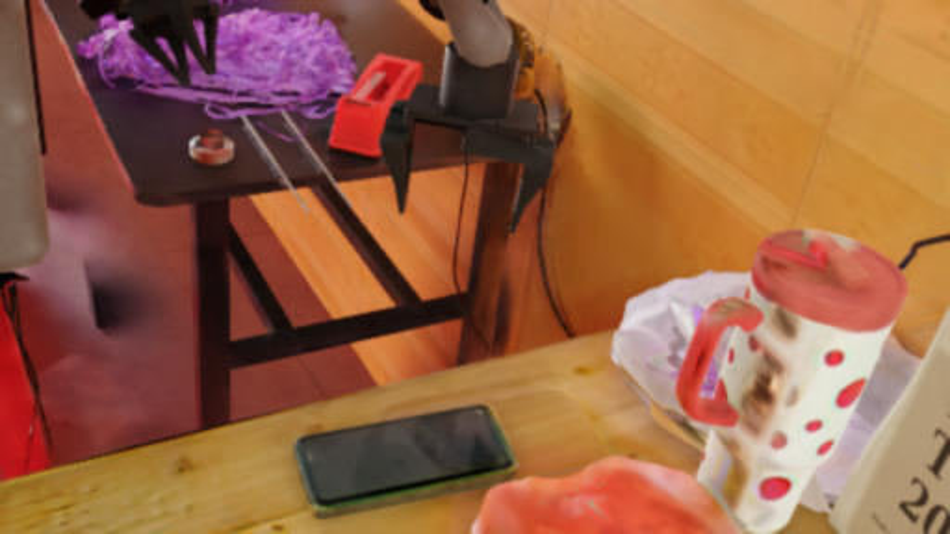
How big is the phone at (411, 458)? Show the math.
True size ≈ 17.0 cm
Endpoints: (298, 480), (508, 440)
Size in the image = √((508 - 298)² + (480 - 440)²) = 214 px
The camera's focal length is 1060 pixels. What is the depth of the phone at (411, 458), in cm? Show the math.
Depth = focal length · true size / size in the image = 1060 · 17.0 / 214 = 84.2 cm
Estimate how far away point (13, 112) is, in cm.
76.7
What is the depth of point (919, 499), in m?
0.757
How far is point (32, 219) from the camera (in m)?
0.820
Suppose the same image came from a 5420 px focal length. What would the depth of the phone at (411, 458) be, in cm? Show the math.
Depth = focal length · true size / size in the image = 5420 · 17.0 / 214 = 430.6 cm
